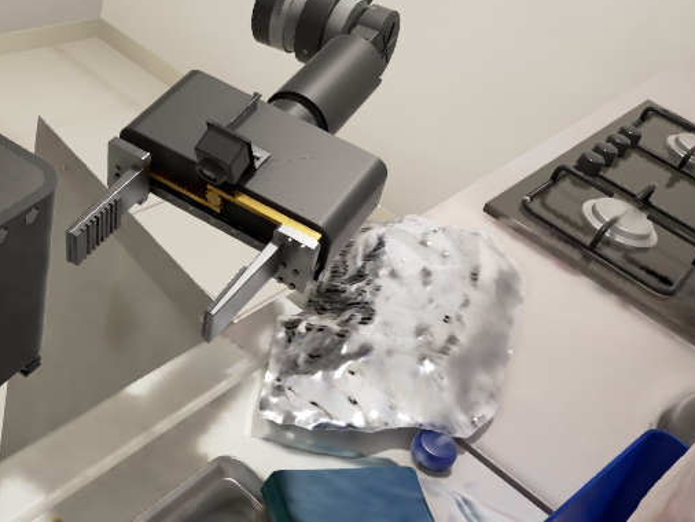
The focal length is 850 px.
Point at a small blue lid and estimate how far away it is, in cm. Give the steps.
Position in the image: (425, 452)
Edges: (410, 445), (457, 457)
Apparent size = √((457 − 410)² + (457 − 445)²) = 49 px
Real size ≈ 3.5 cm
Distance from the camera = focal length × real size ÷ apparent size = 850 × 3.5 ÷ 49 = 60.7 cm
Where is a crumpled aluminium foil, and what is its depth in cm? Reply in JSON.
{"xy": [420, 352], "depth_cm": 68.7}
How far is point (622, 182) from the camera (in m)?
1.09
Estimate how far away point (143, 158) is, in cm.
48.2
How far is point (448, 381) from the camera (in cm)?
67.2
